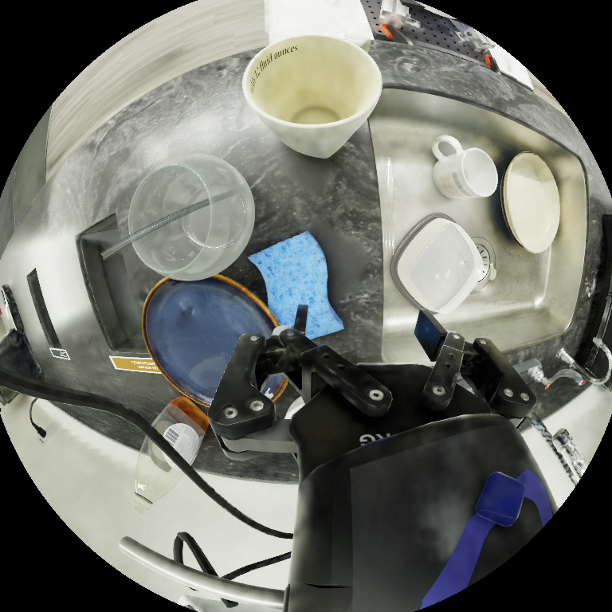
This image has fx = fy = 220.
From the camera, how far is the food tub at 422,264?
321 mm or so.
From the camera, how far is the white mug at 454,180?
260 mm or so.
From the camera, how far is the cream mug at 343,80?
120 mm or so.
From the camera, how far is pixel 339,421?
68 mm or so.
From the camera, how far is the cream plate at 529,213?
286 mm or so.
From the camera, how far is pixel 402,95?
185 mm or so.
